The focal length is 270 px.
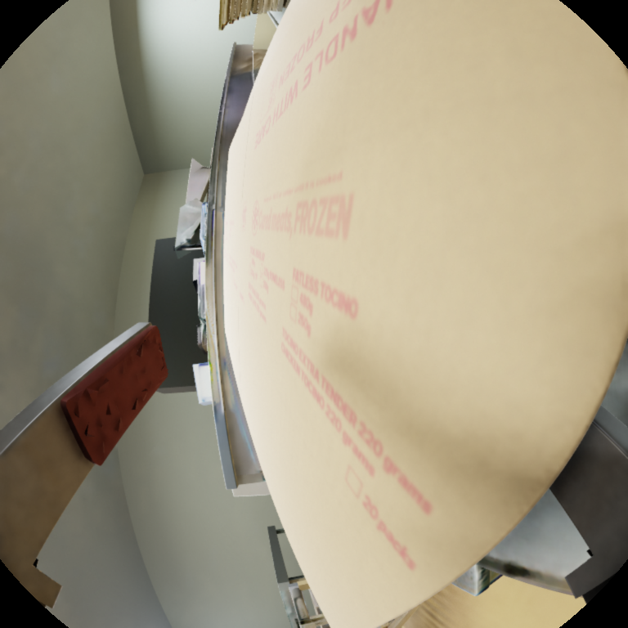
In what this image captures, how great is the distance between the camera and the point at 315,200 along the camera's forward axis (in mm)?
93

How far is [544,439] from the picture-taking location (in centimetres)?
2.5

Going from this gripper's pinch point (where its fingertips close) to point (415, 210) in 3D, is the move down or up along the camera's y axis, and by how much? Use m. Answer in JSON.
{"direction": "up", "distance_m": 0.031}

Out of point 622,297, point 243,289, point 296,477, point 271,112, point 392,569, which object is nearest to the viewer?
point 622,297

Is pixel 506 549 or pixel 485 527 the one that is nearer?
pixel 485 527

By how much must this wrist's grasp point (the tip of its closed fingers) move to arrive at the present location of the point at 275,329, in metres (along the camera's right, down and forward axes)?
(-0.020, -0.002, 0.074)

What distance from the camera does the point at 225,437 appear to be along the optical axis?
1.908 ft

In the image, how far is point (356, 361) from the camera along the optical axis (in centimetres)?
7.2

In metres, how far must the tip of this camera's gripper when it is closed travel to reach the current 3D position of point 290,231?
0.066

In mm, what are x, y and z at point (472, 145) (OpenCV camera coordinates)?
(26, -28, 34)

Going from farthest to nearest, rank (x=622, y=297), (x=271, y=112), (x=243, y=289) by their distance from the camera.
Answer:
(x=243, y=289) → (x=271, y=112) → (x=622, y=297)

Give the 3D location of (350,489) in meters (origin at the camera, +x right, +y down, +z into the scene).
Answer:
(0.012, 0.056, 0.075)

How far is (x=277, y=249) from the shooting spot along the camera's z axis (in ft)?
0.454

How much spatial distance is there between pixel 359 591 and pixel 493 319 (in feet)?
0.365

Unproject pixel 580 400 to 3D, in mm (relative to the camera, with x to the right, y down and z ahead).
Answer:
(33, 11, 21)

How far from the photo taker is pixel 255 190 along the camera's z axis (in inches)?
7.60

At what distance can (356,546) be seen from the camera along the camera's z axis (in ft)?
0.230

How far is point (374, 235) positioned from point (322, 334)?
0.040 meters

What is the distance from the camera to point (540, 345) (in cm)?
2.8

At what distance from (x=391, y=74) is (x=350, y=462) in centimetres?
10.9

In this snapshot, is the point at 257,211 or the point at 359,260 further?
the point at 257,211

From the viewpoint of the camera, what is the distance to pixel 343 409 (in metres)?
0.080

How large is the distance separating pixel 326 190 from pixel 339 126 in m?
0.022

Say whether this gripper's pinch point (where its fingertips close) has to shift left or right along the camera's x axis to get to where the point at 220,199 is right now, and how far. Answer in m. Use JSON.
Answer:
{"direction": "left", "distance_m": 0.329}

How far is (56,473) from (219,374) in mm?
647

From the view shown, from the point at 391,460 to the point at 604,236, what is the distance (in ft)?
0.201

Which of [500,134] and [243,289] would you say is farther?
[243,289]
